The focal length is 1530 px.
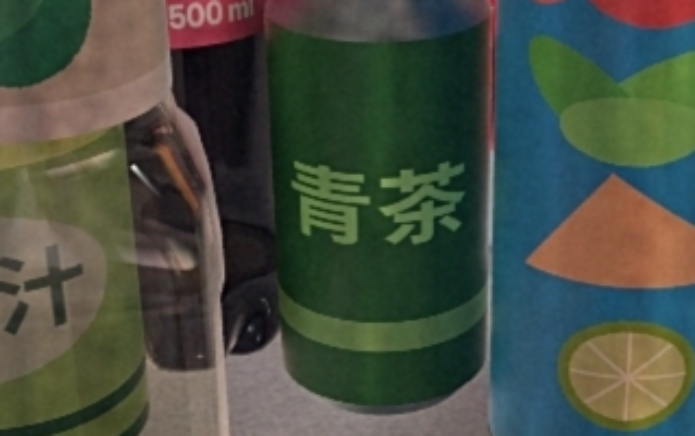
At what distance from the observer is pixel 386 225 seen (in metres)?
0.382

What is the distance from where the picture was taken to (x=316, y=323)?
0.401 m

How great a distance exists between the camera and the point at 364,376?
401 millimetres

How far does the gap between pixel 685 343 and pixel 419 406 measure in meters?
0.085

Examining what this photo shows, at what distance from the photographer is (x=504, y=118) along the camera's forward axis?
0.355 metres

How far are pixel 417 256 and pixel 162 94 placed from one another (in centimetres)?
14.6

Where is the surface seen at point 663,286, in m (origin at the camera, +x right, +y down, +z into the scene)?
(0.072, 0.016, 0.346)

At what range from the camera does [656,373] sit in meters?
0.356

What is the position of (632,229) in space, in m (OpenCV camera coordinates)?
(0.064, 0.003, 0.340)

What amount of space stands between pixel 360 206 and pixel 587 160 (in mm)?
67

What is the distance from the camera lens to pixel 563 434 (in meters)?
0.370

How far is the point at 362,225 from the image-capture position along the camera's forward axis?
38.3cm

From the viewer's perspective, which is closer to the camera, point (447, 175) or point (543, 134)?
point (543, 134)

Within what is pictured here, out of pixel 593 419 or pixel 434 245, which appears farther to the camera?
pixel 434 245

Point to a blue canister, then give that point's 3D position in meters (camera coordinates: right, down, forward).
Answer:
(637,101), at (0.063, -0.025, 0.327)

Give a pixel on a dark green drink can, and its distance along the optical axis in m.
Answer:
(417, 149), 0.374 m

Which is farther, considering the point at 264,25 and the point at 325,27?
the point at 264,25

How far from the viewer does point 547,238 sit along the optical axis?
35.1 centimetres
